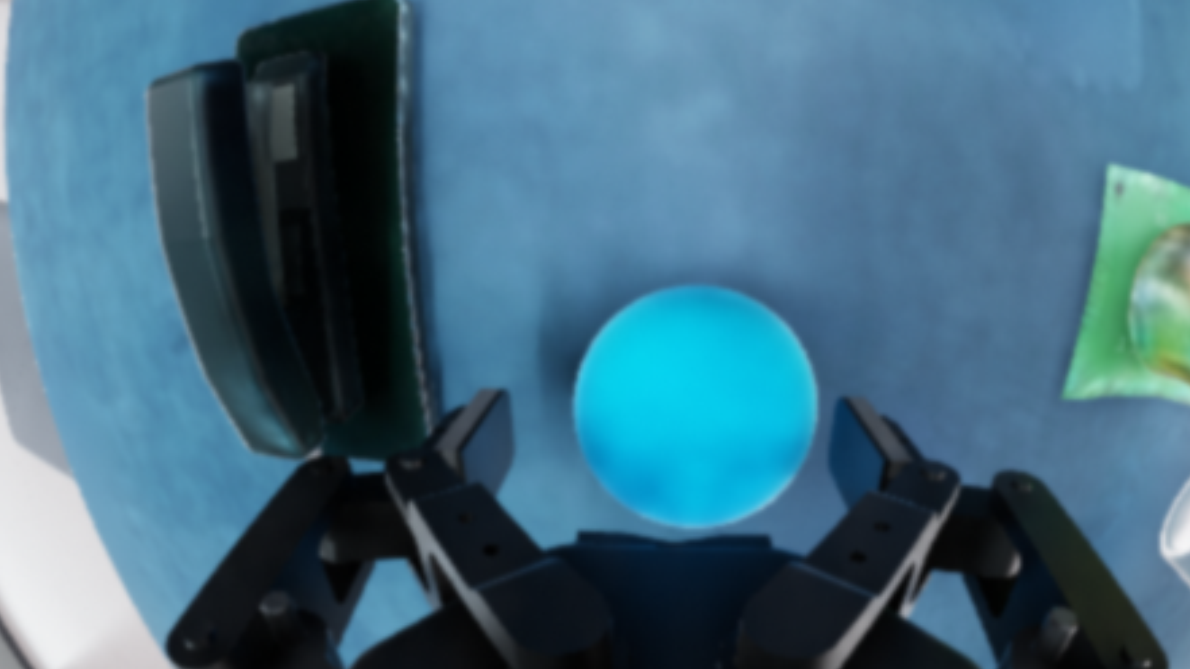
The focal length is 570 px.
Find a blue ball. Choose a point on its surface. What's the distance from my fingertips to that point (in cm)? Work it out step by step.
Where the fingertips would meet: at (672, 418), depth ~ 15.3 cm
Blue ball: at (740, 392), depth ~ 11.9 cm
Forward = object depth - fingertip depth = 11.9 - 15.3 = -3.4 cm
Right of the fingertips ~ 1.3 cm
Down from the fingertips ~ -1.0 cm
Straight-line distance = sqrt(forward**2 + right**2 + down**2) = sqrt((-3.4)**2 + 1.3**2 + (-1.0)**2) = 3.8 cm
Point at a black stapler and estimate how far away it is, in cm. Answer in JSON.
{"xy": [241, 306], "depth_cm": 11.5}
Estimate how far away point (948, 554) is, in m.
0.097
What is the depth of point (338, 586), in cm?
9.1
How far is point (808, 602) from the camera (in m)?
0.060
